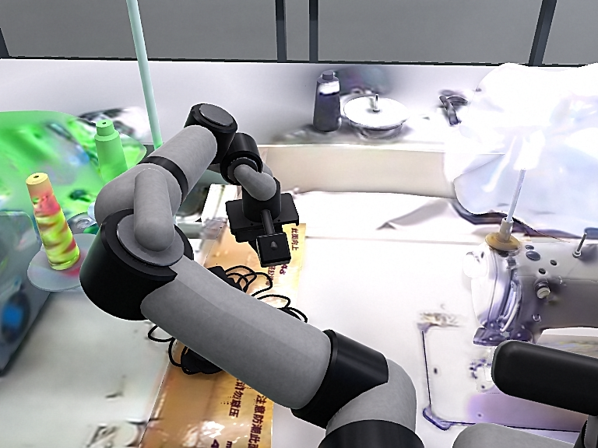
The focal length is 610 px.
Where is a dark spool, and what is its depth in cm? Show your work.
Location: (322, 115)
Opposite edges: (327, 70), (327, 132)
Apparent size = 132 - 70 = 62 px
True size: about 15.4 cm
Distance = focal length * true size / apparent size = 610 * 15.4 / 62 = 151.5 cm
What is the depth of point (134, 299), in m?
0.531
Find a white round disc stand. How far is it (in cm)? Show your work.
Location: (367, 111)
Opposite edges: (344, 105), (402, 126)
Apparent size = sqrt((402 - 344)^2 + (126 - 105)^2) = 62 px
True size: about 16.3 cm
Distance = focal length * true size / apparent size = 610 * 16.3 / 62 = 160.4 cm
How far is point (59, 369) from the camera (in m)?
0.983
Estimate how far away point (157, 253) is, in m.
0.535
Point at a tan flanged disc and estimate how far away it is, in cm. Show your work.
Location: (514, 245)
Opposite edges: (499, 231), (518, 249)
Apparent size = sqrt((518 - 499)^2 + (249 - 231)^2) = 26 px
True size: about 3.5 cm
Distance = focal length * true size / apparent size = 610 * 3.5 / 26 = 82.1 cm
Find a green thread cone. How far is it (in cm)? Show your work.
Location: (110, 147)
Opposite edges: (97, 154), (122, 149)
Apparent size = sqrt((122 - 97)^2 + (154 - 149)^2) = 25 px
True size: about 3.8 cm
Distance = focal length * true size / apparent size = 610 * 3.8 / 25 = 92.7 cm
